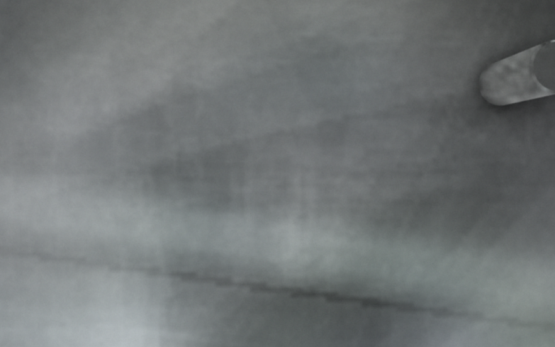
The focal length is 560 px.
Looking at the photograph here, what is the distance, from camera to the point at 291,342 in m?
0.10

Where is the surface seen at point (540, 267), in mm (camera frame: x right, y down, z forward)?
(46, 17, 99)

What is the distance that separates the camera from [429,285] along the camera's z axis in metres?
0.10

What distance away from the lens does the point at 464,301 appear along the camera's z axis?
0.10 metres

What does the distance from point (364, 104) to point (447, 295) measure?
0.04 m

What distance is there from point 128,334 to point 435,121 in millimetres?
65

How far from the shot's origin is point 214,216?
3.82 inches

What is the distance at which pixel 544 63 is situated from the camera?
7.9 cm

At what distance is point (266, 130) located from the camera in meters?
0.10

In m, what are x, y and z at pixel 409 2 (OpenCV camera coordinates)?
(0.023, -0.030, 0.097)

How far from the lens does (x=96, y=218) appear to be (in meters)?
0.10

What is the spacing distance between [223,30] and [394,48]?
0.098ft

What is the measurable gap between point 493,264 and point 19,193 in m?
0.08

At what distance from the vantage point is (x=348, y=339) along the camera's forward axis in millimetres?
98

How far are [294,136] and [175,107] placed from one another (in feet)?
0.07

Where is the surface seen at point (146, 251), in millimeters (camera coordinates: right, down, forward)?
(-22, 13, 97)

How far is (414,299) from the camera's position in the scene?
99 millimetres
